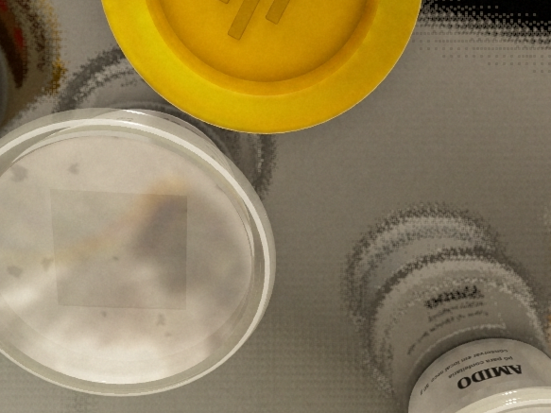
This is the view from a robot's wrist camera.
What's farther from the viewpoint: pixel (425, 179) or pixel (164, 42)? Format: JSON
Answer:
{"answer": "pixel (425, 179)"}
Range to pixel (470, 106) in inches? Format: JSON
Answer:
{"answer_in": 7.2}
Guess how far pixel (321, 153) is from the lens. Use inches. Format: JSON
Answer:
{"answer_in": 7.4}
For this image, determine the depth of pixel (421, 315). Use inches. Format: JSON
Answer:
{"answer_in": 8.2}
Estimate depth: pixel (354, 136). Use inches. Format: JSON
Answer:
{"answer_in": 7.3}
